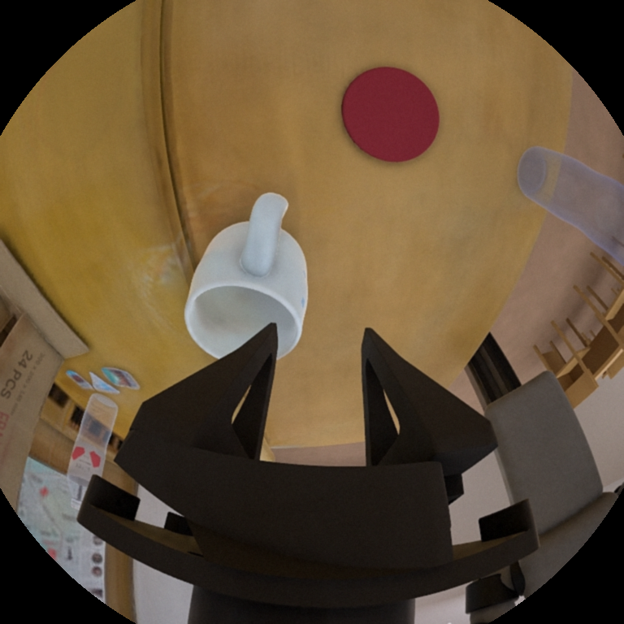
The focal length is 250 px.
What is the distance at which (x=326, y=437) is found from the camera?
624 mm

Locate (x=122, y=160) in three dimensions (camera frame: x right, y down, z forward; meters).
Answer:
(-0.135, -0.108, 0.115)

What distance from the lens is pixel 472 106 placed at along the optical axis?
139 millimetres

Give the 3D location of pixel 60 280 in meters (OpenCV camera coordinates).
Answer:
(-0.275, -0.034, 0.168)

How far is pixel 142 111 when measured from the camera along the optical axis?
0.10 m

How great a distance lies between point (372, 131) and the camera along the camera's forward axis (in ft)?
0.53

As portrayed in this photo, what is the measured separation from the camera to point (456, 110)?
0.475 ft

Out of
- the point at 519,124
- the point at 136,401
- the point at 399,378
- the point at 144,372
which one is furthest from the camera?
the point at 136,401

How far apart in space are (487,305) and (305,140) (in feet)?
1.13

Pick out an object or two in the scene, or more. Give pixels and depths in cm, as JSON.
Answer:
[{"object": "red round coaster", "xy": [377, 97], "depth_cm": 14.1}, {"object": "translucent water bottle", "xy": [558, 189], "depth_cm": 12.8}, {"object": "sticker", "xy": [111, 373], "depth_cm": 27.7}, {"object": "white mug", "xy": [248, 265], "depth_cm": 13.9}]

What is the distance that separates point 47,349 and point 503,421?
75.5cm

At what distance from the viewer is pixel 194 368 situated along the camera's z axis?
277mm

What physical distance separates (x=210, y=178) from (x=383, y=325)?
27.3 cm

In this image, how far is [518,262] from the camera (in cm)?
26.6

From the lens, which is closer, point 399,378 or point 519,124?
point 399,378

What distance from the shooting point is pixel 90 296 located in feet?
0.62

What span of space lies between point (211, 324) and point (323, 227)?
13.6 centimetres

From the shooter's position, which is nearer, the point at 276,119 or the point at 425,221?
the point at 276,119
